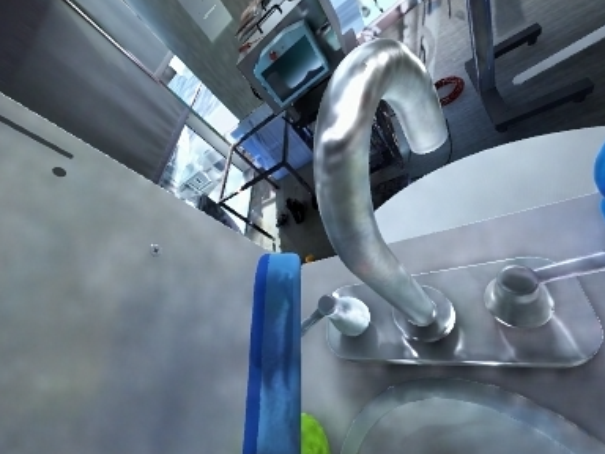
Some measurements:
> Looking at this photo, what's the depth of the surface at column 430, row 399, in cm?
About 15.6 centimetres.
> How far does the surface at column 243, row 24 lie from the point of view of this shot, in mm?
About 1396 millimetres.
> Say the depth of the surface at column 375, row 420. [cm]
About 16.4 centimetres.
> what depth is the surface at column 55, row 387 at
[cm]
About 9.7 centimetres.
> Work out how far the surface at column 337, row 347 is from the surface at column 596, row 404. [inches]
About 5.4 inches.
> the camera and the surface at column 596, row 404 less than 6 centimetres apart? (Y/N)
N.
